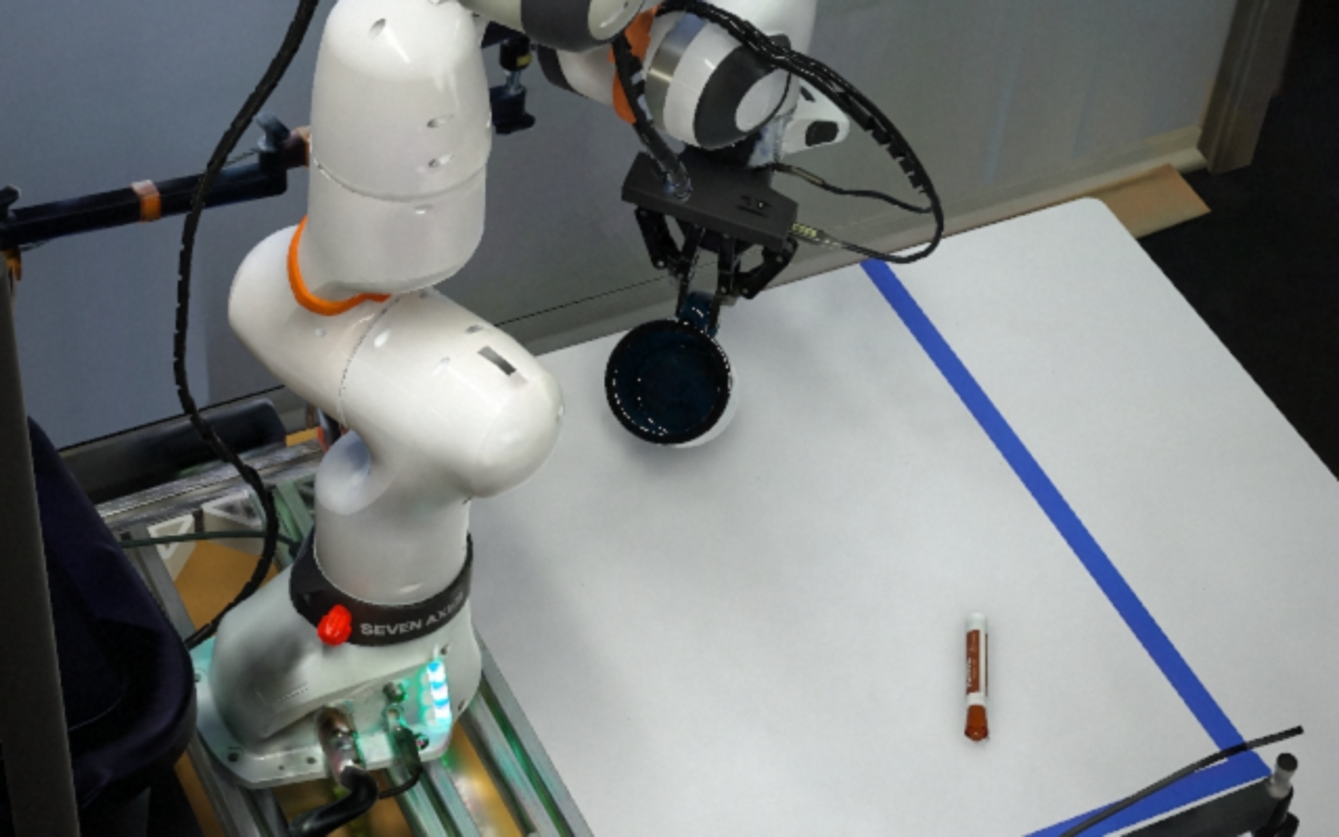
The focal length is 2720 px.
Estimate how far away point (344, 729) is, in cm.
196.1
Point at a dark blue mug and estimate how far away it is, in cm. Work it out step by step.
Position in the image: (670, 400)
Edges: (653, 320), (688, 445)
Size in pixels = sqrt((688 - 653)**2 + (445 - 320)**2) = 130 px
Real size ~ 10.7 cm
Depth = focal length * real size / size in pixels = 2720 * 10.7 / 130 = 223.9 cm
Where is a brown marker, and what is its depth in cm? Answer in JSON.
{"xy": [971, 681], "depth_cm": 215.5}
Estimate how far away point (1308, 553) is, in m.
2.30
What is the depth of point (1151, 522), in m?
2.31
